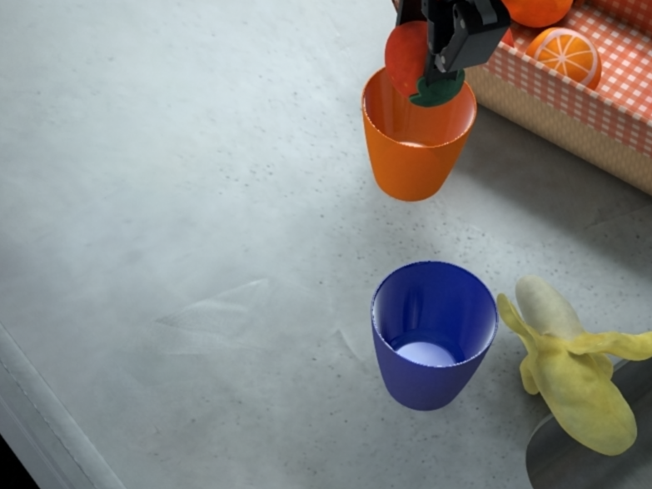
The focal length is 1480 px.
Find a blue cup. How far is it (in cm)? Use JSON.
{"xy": [418, 354], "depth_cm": 95.8}
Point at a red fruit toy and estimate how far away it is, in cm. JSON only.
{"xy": [407, 77], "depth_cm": 93.7}
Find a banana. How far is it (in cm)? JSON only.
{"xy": [584, 364], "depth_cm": 91.8}
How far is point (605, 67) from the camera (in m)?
1.113
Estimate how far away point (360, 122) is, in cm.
108.4
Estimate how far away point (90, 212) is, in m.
1.028
